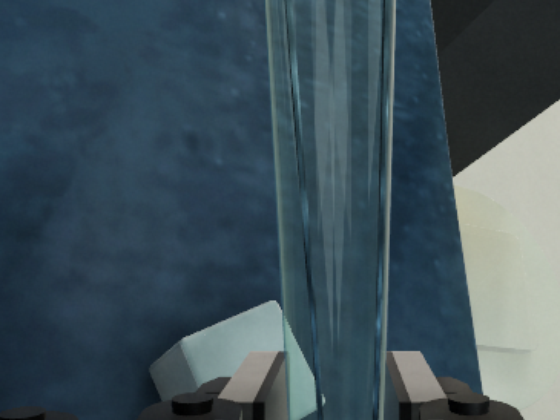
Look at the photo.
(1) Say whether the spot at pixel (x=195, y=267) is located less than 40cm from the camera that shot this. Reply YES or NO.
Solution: YES
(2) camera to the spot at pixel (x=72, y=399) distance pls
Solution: Roughly 23.8cm.
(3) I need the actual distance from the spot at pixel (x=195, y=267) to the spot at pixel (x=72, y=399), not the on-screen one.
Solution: Estimated: 6.2cm.
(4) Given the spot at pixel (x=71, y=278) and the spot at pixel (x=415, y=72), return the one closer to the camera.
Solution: That would be the spot at pixel (x=71, y=278).
